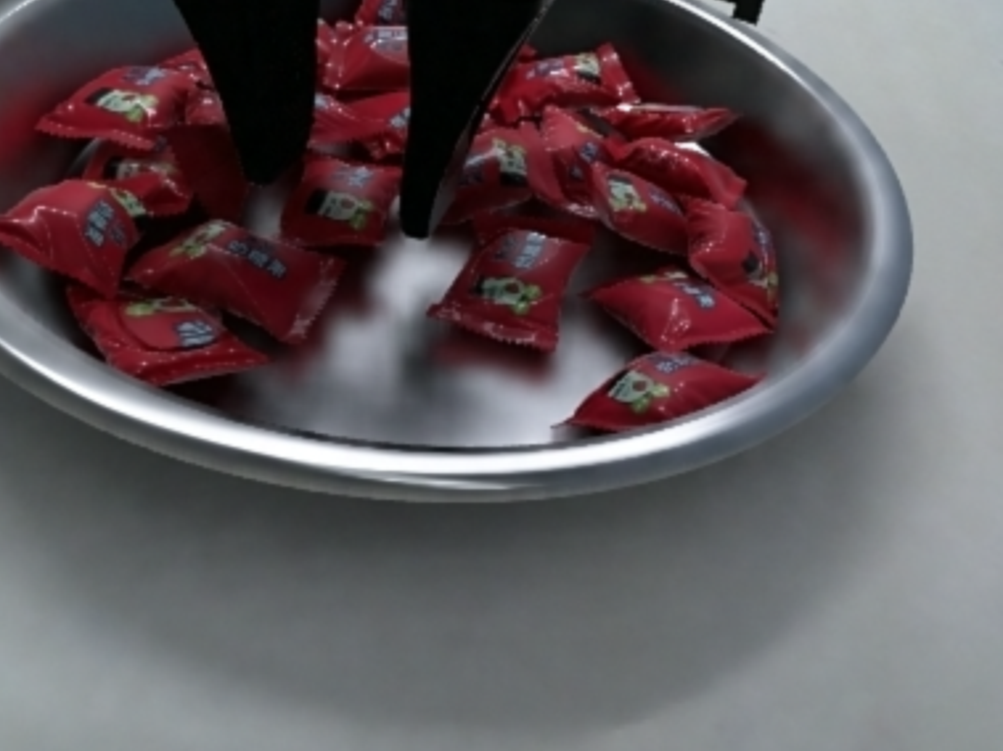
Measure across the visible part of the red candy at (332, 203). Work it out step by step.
Physical size ≈ 2.4 cm
Endpoints: (291, 194), (386, 215)
Apparent size = √((386 − 291)² + (215 − 194)²) = 97 px
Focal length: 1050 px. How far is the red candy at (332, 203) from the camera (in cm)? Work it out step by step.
Distance from the camera = focal length × physical size ÷ apparent size = 1050 × 2.4 ÷ 97 = 26.0 cm
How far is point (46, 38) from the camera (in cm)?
26.3
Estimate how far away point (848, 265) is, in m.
0.253
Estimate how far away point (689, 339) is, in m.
0.237
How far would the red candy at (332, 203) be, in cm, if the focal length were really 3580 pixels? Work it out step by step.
Distance from the camera = focal length × physical size ÷ apparent size = 3580 × 2.4 ÷ 97 = 88.6 cm
